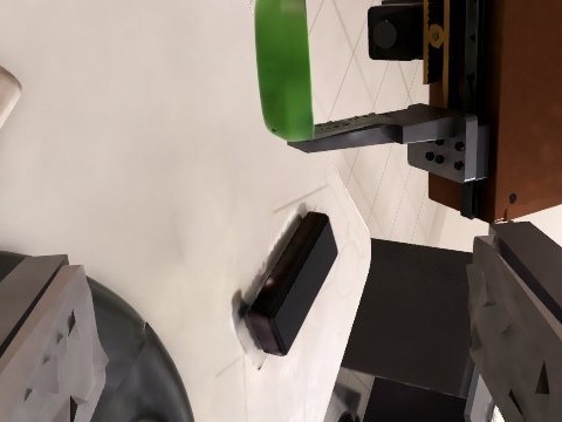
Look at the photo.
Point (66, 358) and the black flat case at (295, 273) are 0.553 metres apart.
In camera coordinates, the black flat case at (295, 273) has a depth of 0.610 metres.
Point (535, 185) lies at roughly 0.275 metres from the camera.
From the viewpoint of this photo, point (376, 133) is 0.246 metres away.
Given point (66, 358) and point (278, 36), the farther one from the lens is point (278, 36).
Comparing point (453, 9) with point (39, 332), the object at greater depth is point (453, 9).
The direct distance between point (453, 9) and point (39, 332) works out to 0.239 metres.
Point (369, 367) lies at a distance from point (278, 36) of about 1.871 metres.
